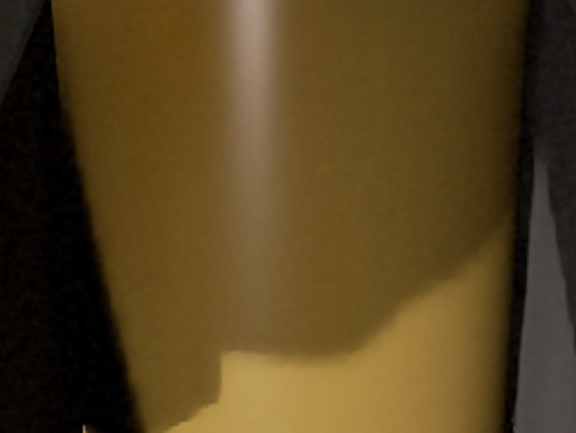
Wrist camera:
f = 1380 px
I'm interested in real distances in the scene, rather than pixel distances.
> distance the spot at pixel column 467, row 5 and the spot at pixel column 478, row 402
Approximately 0.8 in
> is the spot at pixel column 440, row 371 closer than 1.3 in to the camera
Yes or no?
No
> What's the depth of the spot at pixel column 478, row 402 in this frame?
Approximately 2.5 in
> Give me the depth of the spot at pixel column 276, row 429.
Approximately 2.3 in
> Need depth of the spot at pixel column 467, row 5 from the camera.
Approximately 2.0 in
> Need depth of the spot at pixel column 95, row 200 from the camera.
Approximately 2.3 in
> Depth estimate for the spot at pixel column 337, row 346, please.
Approximately 2.2 in
